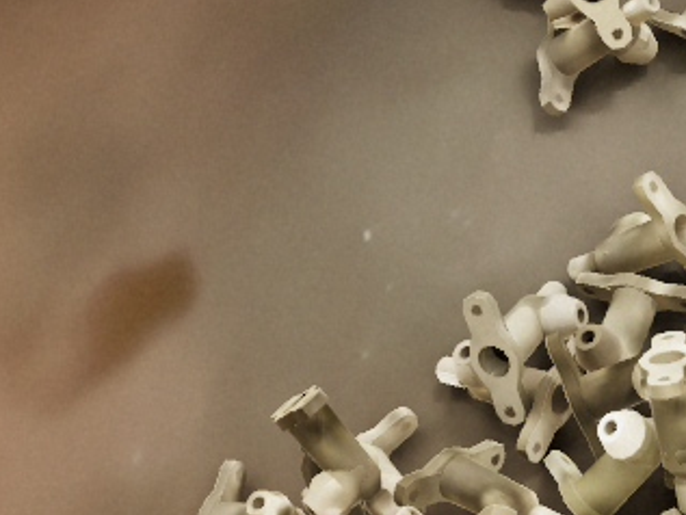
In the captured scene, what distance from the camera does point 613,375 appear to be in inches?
27.63

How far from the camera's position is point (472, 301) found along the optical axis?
71.5cm

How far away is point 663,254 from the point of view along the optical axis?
724mm

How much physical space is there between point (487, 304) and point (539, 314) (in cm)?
2.9

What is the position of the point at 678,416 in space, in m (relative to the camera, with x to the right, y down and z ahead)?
(0.102, 0.048, 0.669)

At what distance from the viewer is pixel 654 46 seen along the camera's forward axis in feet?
2.619

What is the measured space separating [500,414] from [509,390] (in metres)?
0.011

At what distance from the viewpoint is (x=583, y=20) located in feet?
2.656

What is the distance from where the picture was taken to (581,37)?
79.6 centimetres

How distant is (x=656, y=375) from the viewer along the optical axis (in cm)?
65.8

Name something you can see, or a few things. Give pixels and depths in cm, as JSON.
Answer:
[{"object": "pipe fitting", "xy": [641, 455], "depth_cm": 68.3}]

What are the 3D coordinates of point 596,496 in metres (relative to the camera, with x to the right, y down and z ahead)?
(0.079, 0.075, 0.692)

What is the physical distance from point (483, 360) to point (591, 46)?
136mm

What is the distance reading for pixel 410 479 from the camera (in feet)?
2.320
